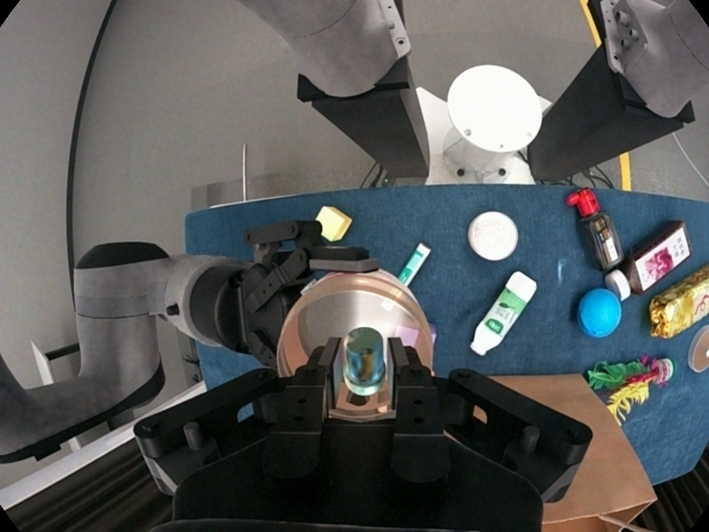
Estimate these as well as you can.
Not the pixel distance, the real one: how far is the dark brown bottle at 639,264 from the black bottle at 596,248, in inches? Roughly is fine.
~3 inches
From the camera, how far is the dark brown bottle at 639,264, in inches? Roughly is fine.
~10 inches
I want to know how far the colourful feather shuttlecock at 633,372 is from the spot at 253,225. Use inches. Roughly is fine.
~26 inches
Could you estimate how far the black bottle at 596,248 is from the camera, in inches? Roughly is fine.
~11 inches
